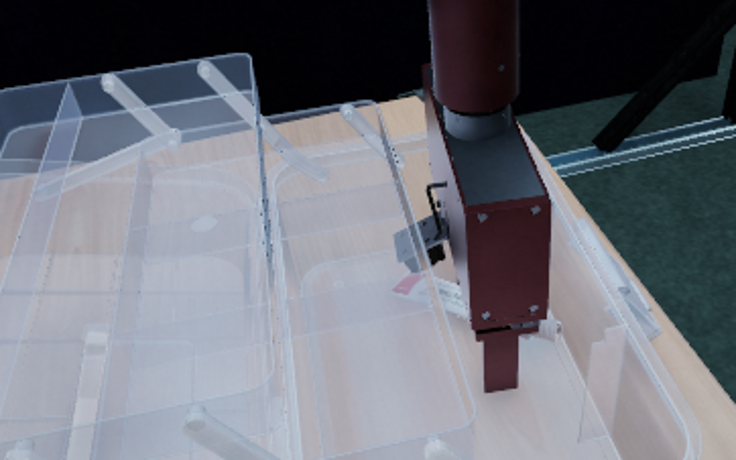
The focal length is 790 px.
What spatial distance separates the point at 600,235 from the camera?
24.47 inches

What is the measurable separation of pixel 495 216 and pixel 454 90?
73mm

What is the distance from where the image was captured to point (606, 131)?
1.716 metres

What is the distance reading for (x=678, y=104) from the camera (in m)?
1.900

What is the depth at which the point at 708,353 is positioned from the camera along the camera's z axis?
1283 millimetres

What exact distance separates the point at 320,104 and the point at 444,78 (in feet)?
4.648

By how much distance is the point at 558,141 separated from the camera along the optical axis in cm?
182.5

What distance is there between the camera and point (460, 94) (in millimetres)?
409

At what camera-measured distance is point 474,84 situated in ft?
1.320

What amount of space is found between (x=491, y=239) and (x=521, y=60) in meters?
1.531

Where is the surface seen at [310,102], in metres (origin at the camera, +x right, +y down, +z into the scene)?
(-0.127, -0.287, 1.792)

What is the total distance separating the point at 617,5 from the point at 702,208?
0.544 meters

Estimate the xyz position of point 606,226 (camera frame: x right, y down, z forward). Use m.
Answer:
(0.487, -0.006, 1.565)

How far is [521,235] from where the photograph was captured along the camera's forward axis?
392mm

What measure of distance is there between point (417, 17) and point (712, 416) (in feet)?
4.587

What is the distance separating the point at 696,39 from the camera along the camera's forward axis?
162.4 centimetres

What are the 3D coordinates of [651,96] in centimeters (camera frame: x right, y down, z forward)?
(61.6, -28.9, 165.6)
